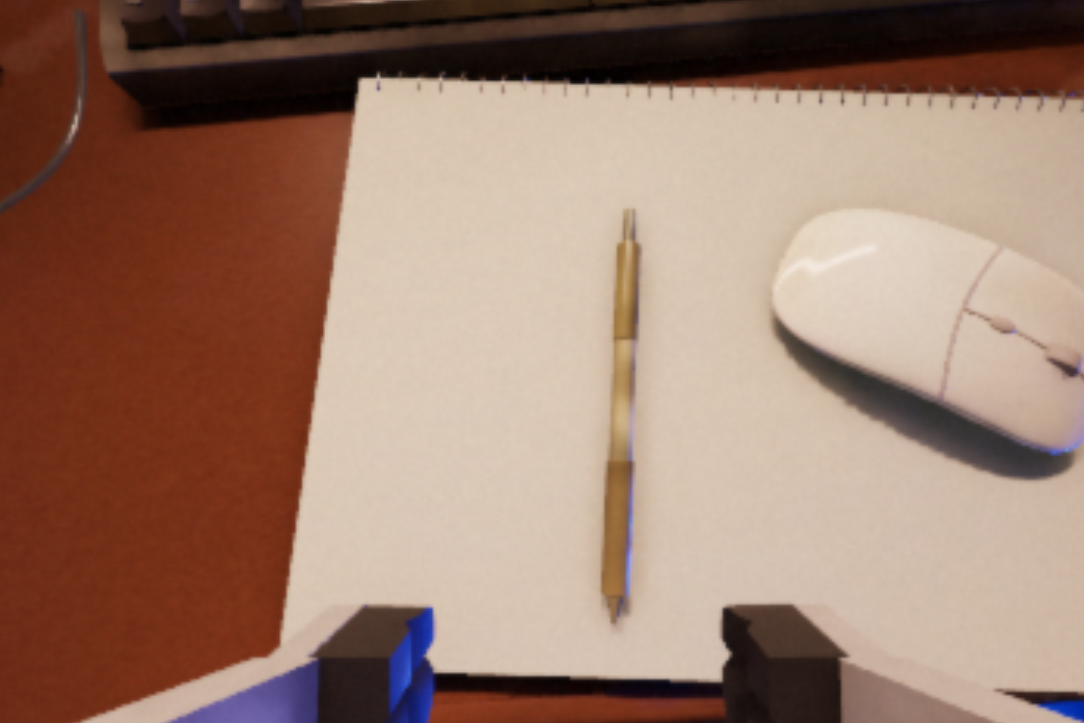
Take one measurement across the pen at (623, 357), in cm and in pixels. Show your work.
Physical size ≈ 14.0 cm
Edge pixels: (613, 622), (629, 209)
Size in pixels = sqrt((629 - 613)^2 + (622 - 209)^2) = 413 px
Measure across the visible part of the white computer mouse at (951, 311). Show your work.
Physical size ≈ 5.7 cm
Edge pixels: (915, 392), (983, 240)
Size in pixels = sqrt((983 - 915)^2 + (392 - 240)^2) = 167 px
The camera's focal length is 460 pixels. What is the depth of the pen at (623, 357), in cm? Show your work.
Distance from the camera = focal length * physical size / size in pixels = 460 * 14.0 / 413 = 15.6 cm
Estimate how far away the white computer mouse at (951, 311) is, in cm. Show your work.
Distance from the camera = focal length * physical size / size in pixels = 460 * 5.7 / 167 = 15.7 cm
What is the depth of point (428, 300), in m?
0.171
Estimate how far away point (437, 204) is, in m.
0.180
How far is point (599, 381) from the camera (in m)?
0.164
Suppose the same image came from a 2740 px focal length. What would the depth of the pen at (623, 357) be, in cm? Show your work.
Distance from the camera = focal length * physical size / size in pixels = 2740 * 14.0 / 413 = 92.9 cm
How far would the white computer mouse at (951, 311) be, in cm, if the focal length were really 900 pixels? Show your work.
Distance from the camera = focal length * physical size / size in pixels = 900 * 5.7 / 167 = 30.7 cm
